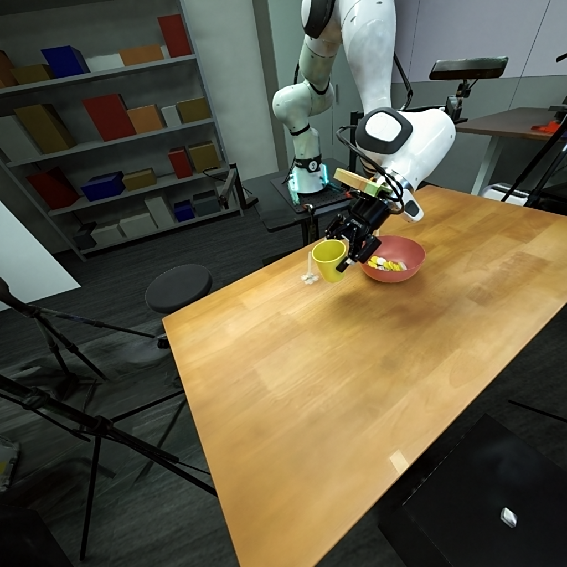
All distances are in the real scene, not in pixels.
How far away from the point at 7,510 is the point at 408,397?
1.492 m

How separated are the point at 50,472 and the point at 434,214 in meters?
2.002

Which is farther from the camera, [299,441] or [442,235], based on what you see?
[442,235]

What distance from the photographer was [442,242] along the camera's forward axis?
75.5 cm

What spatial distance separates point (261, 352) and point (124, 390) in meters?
1.279

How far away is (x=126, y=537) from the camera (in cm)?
91.1

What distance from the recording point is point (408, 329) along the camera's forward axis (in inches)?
21.25

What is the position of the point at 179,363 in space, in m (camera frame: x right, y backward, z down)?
(-0.244, -0.564, 0.187)

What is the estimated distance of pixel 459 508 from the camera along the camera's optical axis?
0.493 m

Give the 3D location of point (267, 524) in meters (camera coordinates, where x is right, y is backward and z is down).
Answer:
(-0.023, -0.339, 0.339)

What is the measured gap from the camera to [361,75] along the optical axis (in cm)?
55.2

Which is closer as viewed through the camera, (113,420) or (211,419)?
(211,419)

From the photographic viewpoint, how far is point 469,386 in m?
0.432

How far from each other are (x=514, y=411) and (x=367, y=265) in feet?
3.431

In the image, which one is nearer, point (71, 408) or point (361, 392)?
point (361, 392)

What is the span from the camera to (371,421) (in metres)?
0.415

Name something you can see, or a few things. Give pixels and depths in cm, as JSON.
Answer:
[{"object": "yellow cup", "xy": [321, 254], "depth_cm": 59.1}]

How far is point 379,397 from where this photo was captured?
441 mm
